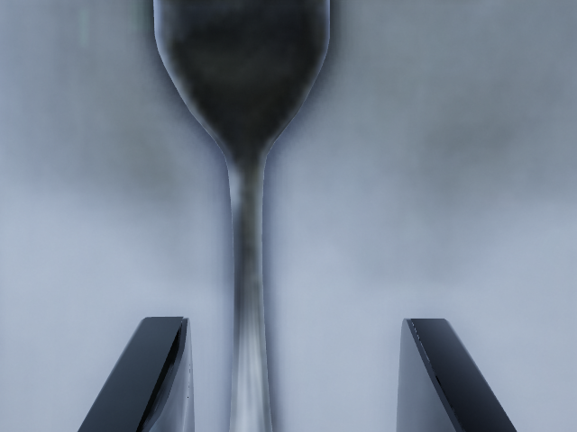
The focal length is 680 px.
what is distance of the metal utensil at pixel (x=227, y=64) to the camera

108 mm

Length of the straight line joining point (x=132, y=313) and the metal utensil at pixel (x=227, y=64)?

51 mm

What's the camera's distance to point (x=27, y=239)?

122 mm

